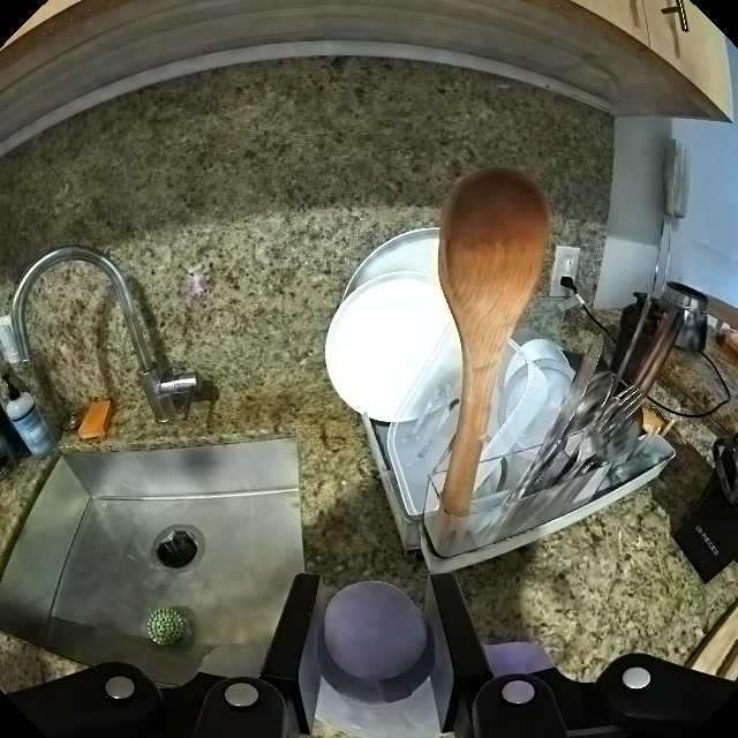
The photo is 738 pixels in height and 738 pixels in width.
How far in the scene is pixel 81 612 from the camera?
1.044 feet

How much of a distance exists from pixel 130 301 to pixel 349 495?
1.478ft

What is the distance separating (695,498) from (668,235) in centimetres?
73.1

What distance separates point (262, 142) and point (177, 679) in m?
0.805

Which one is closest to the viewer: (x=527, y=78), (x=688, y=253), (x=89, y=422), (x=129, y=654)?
(x=129, y=654)

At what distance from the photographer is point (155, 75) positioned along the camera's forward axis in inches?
11.99

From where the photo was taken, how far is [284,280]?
534mm

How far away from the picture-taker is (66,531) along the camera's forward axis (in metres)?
0.421

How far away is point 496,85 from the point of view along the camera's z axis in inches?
15.98

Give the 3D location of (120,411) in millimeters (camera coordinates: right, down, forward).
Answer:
(-521, 88, 569)

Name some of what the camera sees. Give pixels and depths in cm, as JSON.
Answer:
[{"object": "green scrubber", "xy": [166, 629], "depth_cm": 32.1}, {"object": "wooden spoon", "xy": [486, 292], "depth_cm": 18.3}, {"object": "faucet", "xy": [68, 253], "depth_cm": 32.8}, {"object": "table knife", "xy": [555, 430], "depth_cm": 26.1}]

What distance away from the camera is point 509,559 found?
32.2 centimetres

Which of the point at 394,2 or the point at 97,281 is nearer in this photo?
the point at 394,2

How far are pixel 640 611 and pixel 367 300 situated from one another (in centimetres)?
51.8

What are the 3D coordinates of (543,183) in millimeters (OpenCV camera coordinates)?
(331, -351, 512)

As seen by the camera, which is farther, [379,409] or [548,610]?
[379,409]

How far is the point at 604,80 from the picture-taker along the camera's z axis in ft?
1.071

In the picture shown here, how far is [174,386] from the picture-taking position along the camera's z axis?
1.710 feet
